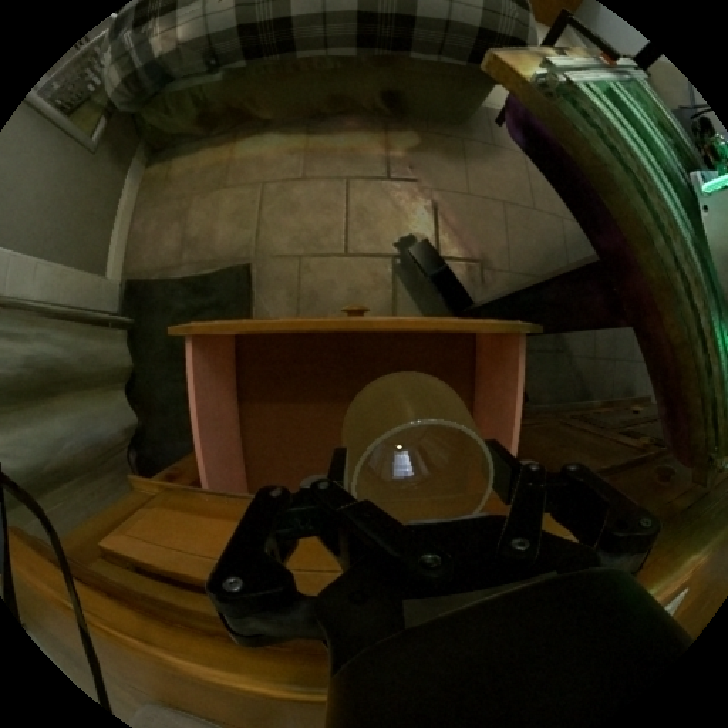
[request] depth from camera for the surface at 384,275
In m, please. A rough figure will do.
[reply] 0.93
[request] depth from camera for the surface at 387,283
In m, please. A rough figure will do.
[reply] 0.93
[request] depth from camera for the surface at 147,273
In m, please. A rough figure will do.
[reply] 0.90
